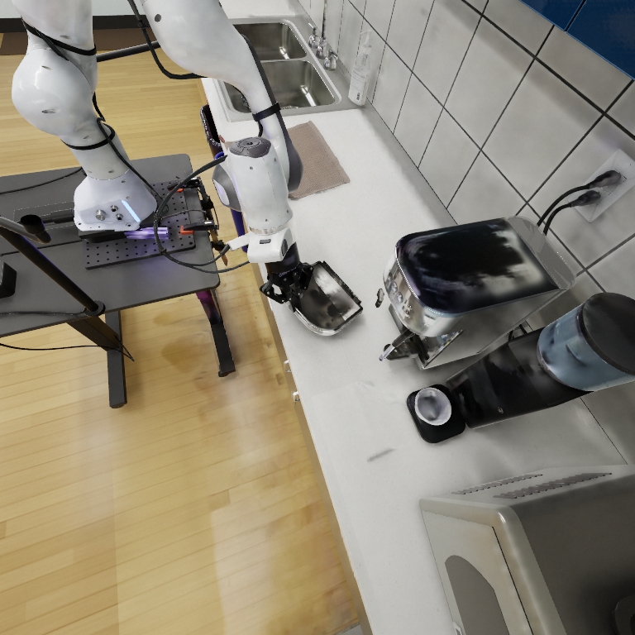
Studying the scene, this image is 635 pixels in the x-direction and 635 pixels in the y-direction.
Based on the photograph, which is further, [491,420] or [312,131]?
[312,131]

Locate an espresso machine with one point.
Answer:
(470,288)

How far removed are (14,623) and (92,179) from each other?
1.519 meters

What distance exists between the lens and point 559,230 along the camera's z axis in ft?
2.215

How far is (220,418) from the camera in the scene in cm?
143.2

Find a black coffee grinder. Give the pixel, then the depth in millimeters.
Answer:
(516,373), 507 millimeters

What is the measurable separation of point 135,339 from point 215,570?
3.594ft

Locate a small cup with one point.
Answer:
[432, 412]

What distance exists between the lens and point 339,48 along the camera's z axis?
138.0cm

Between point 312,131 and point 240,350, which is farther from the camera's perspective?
point 240,350

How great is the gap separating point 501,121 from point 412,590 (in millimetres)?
1012

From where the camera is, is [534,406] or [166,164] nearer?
[534,406]

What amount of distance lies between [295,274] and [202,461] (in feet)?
3.588

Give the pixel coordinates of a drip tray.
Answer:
[329,318]

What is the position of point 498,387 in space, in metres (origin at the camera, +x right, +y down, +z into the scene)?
(0.327, 0.127, 0.554)

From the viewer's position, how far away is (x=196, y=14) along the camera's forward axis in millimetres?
429

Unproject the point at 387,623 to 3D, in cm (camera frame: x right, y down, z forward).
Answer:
(11.6, 50.9, 50.9)

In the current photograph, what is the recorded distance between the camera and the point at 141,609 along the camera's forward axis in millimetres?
1106

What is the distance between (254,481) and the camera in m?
1.324

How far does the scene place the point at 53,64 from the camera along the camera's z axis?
57.5cm

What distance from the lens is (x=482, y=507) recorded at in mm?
394
